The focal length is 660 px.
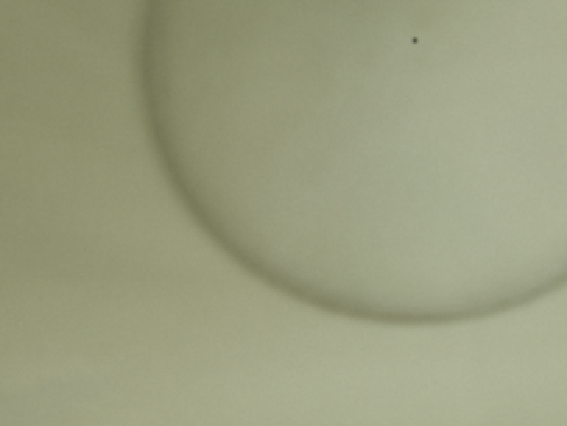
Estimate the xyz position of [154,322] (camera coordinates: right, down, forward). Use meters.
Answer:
(-0.023, 0.021, 0.129)

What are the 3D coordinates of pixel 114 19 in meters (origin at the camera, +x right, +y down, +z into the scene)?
(-0.057, -0.067, 0.249)

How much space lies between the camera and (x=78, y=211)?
0.560 feet

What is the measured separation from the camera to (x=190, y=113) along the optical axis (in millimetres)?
258

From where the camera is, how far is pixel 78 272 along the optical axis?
5.40 inches

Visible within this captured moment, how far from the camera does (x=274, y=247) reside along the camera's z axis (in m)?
0.24

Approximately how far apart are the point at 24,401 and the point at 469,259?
17.8 cm

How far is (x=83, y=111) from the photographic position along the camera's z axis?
21.6 cm

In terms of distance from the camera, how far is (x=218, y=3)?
0.26 meters

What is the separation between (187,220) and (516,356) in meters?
0.14

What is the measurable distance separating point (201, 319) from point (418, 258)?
106 millimetres

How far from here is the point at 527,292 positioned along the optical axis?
0.719 feet

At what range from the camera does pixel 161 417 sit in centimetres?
7.8

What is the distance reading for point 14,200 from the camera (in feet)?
0.49

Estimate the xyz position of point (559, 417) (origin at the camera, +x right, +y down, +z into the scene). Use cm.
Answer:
(3.2, 2.4, 7.1)
